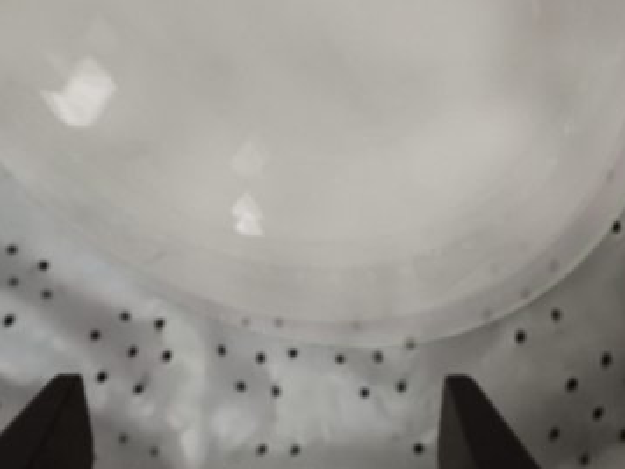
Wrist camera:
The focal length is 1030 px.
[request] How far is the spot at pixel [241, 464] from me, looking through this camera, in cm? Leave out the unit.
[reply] 37.9
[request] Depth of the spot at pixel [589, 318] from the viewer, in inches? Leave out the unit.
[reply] 12.1
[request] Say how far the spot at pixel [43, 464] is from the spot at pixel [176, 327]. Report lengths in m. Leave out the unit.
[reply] 0.300
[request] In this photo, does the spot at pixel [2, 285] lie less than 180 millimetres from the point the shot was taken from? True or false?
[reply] False.
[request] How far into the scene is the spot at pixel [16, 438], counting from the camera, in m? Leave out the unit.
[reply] 0.108
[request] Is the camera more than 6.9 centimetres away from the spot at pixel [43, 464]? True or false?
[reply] True.
